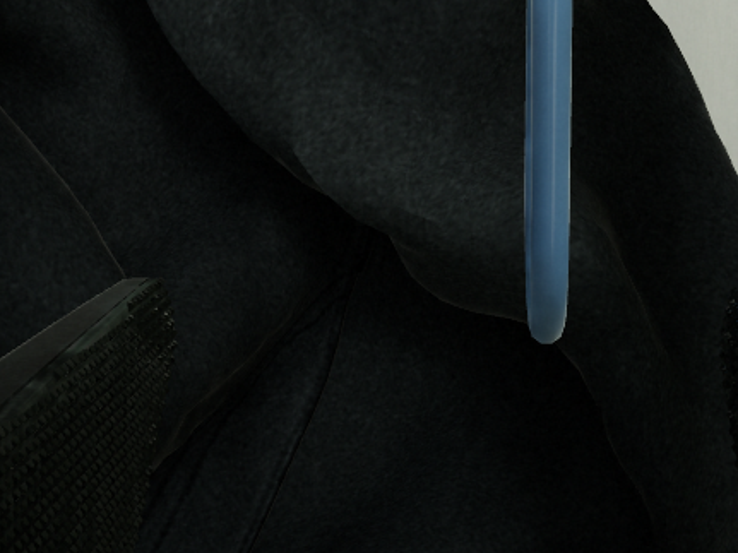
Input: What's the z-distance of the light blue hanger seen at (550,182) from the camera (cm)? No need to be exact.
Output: Roughly 13 cm.
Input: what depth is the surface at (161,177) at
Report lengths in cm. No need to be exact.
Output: Roughly 34 cm.
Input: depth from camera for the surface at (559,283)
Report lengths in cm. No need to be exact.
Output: Roughly 13 cm.
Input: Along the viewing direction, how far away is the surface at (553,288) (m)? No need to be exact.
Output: Roughly 0.13 m.
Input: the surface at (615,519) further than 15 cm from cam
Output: Yes.
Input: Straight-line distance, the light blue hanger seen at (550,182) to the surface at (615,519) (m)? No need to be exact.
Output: Roughly 0.22 m.
